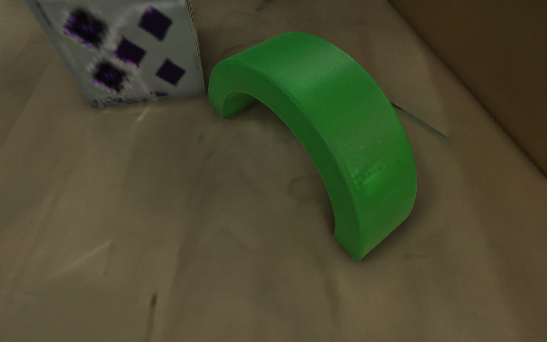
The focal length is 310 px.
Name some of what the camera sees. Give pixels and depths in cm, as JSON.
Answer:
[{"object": "green arch", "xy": [342, 135], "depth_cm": 13.2}]

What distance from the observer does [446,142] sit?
0.685ft

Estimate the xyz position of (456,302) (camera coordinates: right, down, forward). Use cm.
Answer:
(9.2, 6.6, 15.7)

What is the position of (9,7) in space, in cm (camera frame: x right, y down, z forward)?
(-23.6, -14.6, 28.0)

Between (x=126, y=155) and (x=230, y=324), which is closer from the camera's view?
(x=230, y=324)

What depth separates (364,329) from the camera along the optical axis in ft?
0.492

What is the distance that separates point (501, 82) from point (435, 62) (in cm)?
5.6

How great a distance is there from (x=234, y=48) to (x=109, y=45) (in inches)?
3.89

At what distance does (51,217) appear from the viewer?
6.98 inches

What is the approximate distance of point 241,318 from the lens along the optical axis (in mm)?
152

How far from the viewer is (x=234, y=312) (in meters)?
0.153

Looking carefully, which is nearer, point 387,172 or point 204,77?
point 387,172

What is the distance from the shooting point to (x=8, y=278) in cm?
16.0

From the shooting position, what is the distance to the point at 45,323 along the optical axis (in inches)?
5.89

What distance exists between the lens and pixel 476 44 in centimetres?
21.6

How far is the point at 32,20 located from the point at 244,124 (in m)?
0.219

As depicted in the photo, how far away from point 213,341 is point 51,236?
0.106 metres

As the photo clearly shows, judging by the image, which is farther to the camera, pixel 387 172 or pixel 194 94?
pixel 194 94
